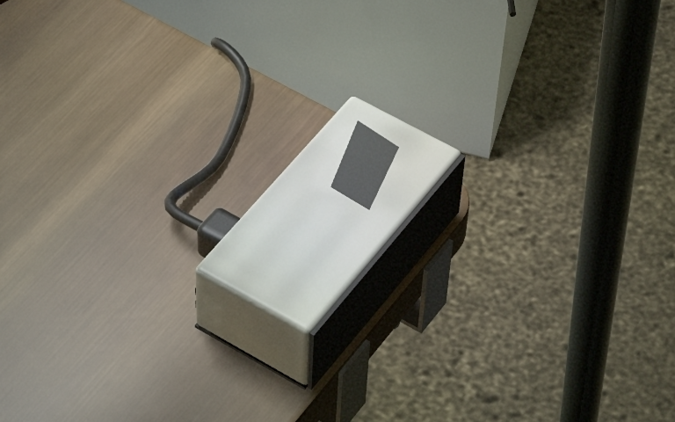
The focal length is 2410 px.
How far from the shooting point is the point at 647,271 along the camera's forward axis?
2291 mm

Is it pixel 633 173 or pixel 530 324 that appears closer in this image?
pixel 633 173

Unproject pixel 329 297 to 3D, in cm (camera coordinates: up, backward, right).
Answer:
(-4.0, -112.6, -0.4)

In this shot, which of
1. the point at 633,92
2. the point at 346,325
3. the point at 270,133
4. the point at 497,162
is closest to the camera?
the point at 346,325

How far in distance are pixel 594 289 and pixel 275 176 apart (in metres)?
0.35

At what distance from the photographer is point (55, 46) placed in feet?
4.21

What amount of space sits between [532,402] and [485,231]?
7.91 inches

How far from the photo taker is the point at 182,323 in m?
1.17

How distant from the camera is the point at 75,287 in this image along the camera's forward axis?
3.881 feet

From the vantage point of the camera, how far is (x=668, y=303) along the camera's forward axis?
2267 mm

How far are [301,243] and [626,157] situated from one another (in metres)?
0.34

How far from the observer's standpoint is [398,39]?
2279 millimetres

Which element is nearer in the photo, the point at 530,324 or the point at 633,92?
the point at 633,92

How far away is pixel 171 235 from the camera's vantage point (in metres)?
1.21

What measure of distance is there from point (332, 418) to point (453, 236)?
0.365 feet

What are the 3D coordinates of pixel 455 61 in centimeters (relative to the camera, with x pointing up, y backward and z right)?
(14.2, -227.7, 11.2)

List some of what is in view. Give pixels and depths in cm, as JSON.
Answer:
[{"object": "white box", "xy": [269, 293], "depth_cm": 112.6}]

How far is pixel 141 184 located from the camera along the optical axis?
4.023ft
